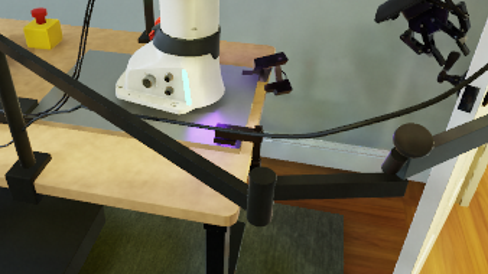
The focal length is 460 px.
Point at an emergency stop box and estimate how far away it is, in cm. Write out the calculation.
Pixel: (45, 28)
Opposite edges: (37, 7), (46, 48)
Size in the image = √((46 − 37)² + (48 − 7)²) = 42 px
Real size ≈ 10.4 cm
Distance = focal length × real size ÷ size in the image = 460 × 10.4 ÷ 42 = 113.9 cm
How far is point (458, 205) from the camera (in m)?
1.855
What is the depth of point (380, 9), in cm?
93.0
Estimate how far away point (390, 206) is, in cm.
184.9
